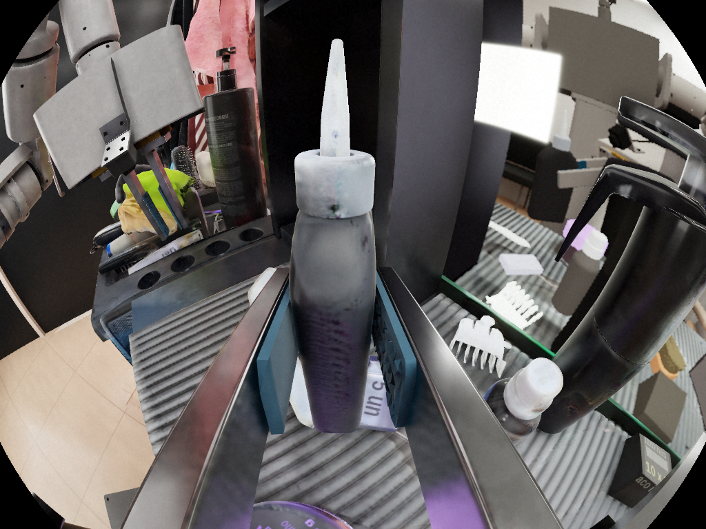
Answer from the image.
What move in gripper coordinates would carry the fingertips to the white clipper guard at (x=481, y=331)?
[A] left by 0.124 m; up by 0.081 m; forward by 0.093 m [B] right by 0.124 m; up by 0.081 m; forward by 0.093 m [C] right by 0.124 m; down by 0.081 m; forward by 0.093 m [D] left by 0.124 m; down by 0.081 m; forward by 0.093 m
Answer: C
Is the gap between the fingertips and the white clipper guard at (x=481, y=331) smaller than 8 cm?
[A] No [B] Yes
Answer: A
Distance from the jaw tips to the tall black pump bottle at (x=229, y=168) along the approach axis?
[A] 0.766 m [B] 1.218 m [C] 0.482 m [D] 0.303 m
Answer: D
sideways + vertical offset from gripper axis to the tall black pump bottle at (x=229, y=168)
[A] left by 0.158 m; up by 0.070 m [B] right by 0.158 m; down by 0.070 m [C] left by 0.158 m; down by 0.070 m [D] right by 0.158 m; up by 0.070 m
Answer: A
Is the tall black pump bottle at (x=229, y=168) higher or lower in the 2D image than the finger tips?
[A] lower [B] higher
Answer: B
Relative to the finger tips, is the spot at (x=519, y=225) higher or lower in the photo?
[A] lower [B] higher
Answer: B
